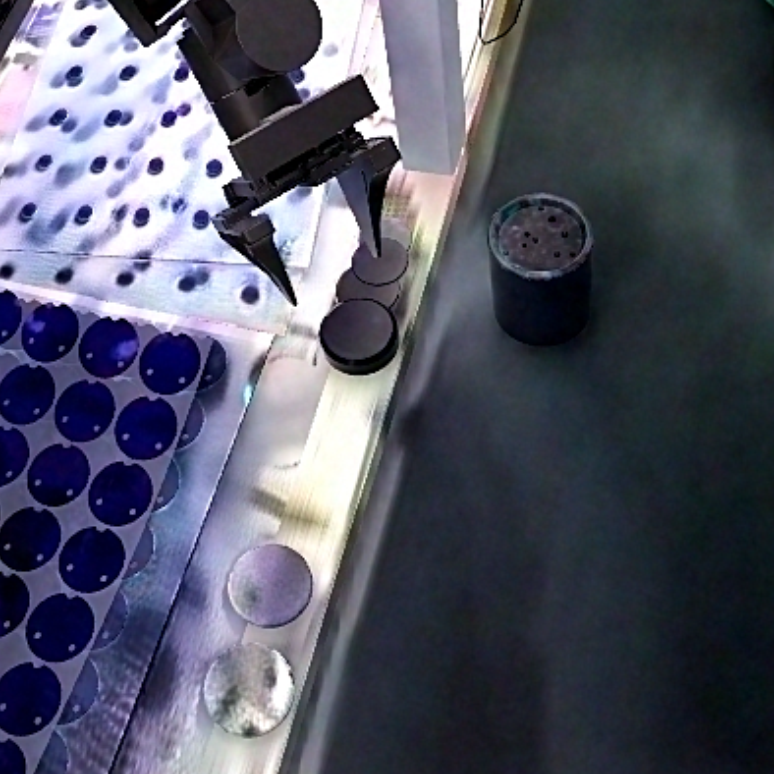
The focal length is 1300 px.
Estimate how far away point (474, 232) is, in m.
1.03
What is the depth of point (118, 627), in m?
0.87
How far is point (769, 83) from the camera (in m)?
1.05
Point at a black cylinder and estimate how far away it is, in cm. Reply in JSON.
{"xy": [531, 313], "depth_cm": 92.2}
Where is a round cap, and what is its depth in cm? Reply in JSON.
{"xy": [264, 600], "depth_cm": 86.7}
